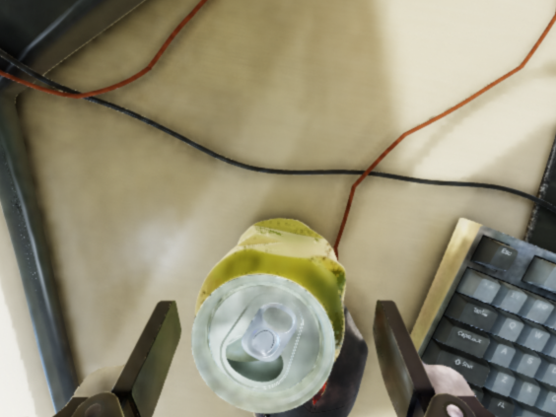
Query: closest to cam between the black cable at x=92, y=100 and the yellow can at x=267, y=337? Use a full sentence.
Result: Of the two, the black cable at x=92, y=100 and the yellow can at x=267, y=337, the one nearest the camera is the yellow can.
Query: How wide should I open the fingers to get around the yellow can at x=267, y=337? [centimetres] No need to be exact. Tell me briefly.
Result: Measured across, the yellow can at x=267, y=337 comes to 6 cm.
